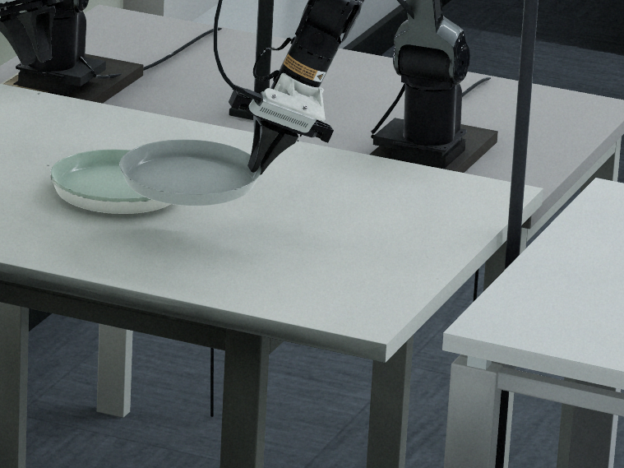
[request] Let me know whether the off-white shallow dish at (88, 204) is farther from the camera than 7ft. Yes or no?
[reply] Yes.
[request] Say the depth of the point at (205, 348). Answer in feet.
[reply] Close to 19.4ft.
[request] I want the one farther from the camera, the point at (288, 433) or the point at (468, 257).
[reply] the point at (288, 433)
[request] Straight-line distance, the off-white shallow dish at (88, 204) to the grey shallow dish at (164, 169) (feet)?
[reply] Close to 0.4ft.
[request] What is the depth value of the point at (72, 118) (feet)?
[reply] The point at (72, 118) sits about 15.8ft away.
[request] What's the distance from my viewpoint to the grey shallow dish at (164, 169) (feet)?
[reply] The camera is 14.6ft from the grey shallow dish at (164, 169).
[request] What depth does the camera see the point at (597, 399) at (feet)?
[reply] It's roughly 13.6ft from the lens.
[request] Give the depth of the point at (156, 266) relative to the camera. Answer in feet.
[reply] About 14.2ft from the camera.
